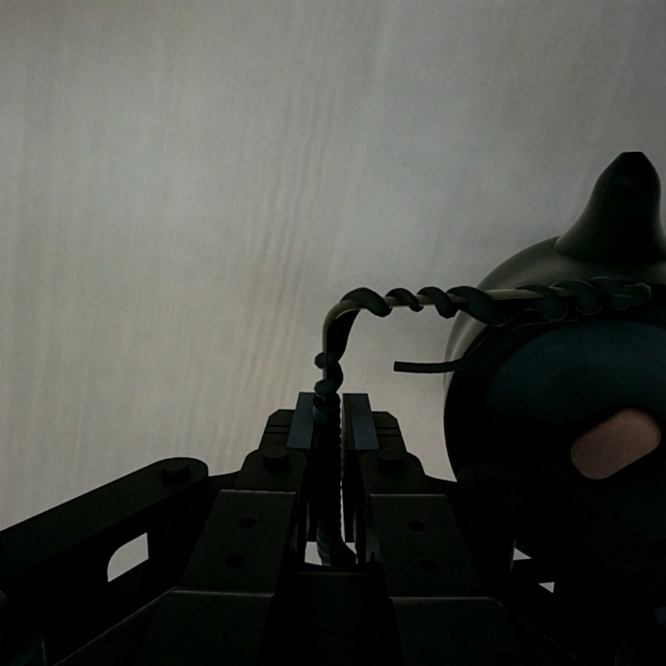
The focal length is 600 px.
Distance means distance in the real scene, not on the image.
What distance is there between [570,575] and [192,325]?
0.24 metres

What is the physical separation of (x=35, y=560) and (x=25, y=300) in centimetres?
29.1

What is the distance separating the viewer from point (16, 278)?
1.104 feet

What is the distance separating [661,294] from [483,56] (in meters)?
0.14

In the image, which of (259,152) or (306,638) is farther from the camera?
(259,152)

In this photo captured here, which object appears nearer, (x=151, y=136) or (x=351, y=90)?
(x=351, y=90)

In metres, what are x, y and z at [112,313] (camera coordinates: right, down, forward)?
(-0.118, -0.011, 0.319)

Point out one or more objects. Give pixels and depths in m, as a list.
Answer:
- black teapot (606, 268): 0.147 m

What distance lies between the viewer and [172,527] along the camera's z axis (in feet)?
0.35

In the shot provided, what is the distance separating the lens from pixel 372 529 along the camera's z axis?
90mm

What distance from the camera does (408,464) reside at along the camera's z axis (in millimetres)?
115

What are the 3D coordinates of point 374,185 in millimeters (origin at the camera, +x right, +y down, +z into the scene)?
(18, -64, 256)

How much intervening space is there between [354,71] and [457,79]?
0.04 metres

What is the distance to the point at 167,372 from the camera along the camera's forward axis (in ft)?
1.04

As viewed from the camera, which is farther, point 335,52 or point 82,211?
point 82,211

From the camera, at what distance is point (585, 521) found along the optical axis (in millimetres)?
97

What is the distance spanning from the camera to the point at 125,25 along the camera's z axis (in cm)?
27.8

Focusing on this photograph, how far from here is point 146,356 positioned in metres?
0.32
